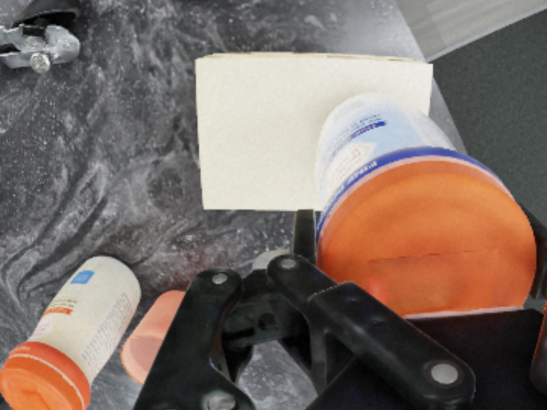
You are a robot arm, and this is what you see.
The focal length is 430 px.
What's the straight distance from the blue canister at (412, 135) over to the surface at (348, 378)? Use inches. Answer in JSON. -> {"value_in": 4.4}
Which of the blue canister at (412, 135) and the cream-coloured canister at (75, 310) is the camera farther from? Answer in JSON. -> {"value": "cream-coloured canister"}
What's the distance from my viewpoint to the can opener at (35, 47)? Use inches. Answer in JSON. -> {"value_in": 12.1}
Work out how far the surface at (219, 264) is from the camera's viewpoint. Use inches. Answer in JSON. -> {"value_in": 16.2}
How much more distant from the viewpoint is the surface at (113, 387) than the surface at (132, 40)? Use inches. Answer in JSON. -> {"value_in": 6.6}
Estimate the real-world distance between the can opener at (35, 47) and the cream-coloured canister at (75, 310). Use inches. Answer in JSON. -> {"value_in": 8.7}
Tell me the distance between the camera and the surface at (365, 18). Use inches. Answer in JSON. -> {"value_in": 12.2}
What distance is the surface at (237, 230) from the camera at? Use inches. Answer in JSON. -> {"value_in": 15.5}
